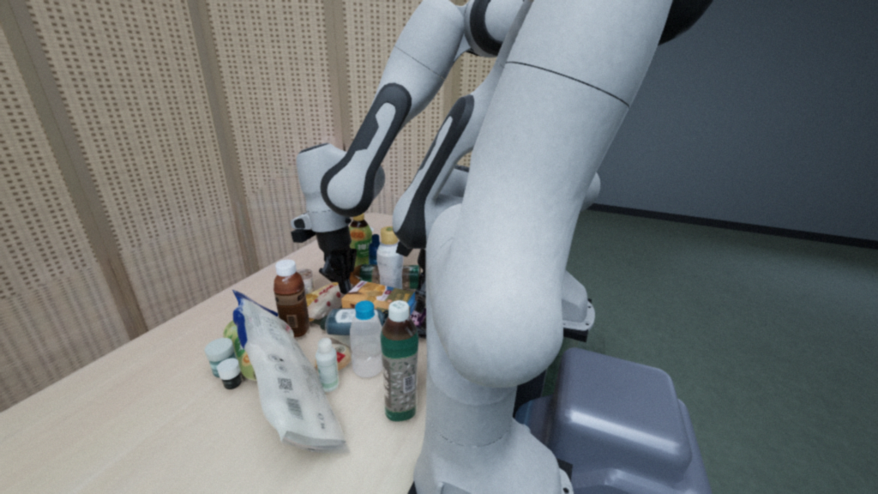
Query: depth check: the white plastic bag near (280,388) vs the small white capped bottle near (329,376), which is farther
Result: small white capped bottle
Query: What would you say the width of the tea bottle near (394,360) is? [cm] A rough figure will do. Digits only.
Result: 5
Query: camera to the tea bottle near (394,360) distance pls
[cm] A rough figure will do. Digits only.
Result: 55
